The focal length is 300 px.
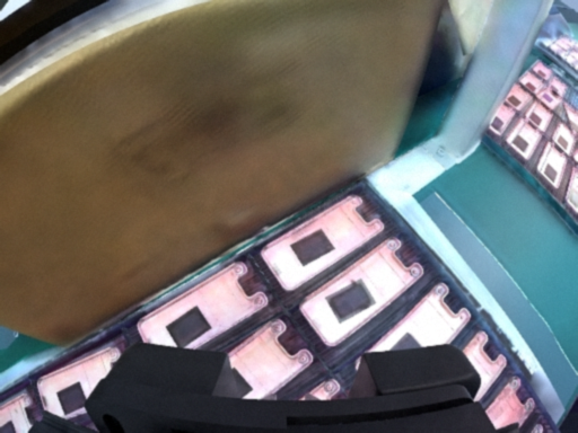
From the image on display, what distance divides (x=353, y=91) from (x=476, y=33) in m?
0.22

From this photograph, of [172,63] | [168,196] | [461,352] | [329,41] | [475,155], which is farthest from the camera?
[475,155]

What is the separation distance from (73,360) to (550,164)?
602 millimetres

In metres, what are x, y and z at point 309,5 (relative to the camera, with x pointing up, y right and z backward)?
(0.102, 0.010, -0.119)

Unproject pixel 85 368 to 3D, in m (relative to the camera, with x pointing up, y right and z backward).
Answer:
(-0.127, -0.170, -0.186)

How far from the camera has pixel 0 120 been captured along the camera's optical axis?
7.1 cm

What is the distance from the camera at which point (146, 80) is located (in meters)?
0.10

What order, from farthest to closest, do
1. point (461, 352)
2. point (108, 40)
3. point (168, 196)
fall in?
point (168, 196) → point (108, 40) → point (461, 352)

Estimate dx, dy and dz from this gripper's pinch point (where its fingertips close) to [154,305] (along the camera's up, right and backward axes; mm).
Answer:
(26, -109, -78)

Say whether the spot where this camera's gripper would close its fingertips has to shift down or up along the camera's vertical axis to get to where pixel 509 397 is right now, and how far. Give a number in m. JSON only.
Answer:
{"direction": "down", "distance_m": 0.057}

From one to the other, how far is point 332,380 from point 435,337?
0.292 feet

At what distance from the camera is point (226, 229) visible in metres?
0.23

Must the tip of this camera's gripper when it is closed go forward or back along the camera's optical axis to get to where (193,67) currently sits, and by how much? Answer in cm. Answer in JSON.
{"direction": "back", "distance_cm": 2.3}

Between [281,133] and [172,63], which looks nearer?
[172,63]

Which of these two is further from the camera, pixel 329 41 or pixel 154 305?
pixel 154 305

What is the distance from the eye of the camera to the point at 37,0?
22.3 centimetres

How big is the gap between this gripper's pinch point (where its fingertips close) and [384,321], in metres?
0.11

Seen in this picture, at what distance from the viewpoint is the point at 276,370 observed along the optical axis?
7.69 inches

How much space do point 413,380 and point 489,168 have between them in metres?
0.36

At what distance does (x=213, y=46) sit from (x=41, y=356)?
0.30 m

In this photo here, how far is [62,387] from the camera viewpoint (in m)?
0.17

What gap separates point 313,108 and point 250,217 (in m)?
0.10

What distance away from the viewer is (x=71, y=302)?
0.17m

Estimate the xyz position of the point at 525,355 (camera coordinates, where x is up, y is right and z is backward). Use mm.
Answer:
(-131, 222, -196)

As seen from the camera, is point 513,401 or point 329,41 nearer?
point 329,41

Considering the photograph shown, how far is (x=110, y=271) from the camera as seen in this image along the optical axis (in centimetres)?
17.7

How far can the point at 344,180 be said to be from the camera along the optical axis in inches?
11.17
